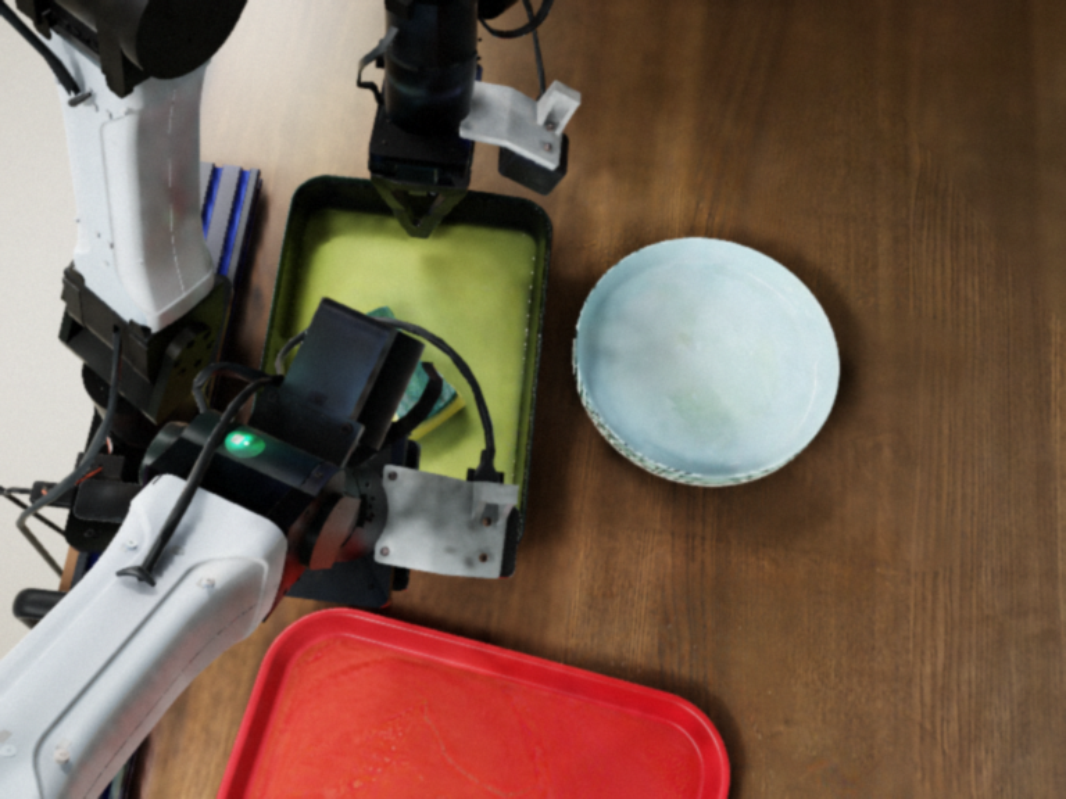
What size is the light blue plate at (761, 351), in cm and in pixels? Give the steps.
Real size ≈ 18.3 cm
Edge pixels: (576, 358), (838, 358)
Apparent size = 838 - 576 = 262 px
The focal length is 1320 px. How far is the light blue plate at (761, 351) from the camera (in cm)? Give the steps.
Distance = focal length × real size / apparent size = 1320 × 18.3 / 262 = 92.2 cm
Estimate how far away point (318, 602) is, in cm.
86.0
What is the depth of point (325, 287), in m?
0.935
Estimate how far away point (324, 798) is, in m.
0.811
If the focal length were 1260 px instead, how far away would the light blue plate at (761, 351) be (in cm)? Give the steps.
Distance = focal length × real size / apparent size = 1260 × 18.3 / 262 = 88.0 cm
